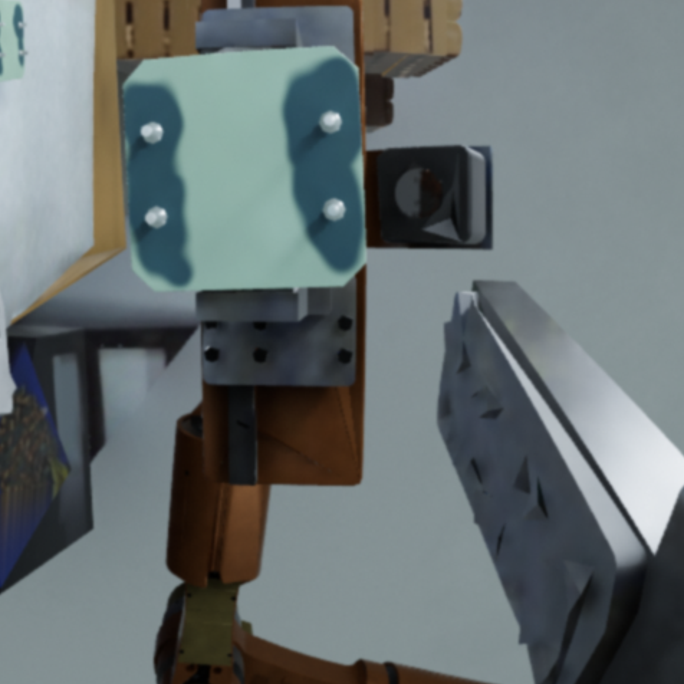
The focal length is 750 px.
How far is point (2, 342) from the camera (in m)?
0.071
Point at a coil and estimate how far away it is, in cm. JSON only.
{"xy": [245, 127], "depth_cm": 10.9}
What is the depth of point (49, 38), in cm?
39.7
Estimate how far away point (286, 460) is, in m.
0.200
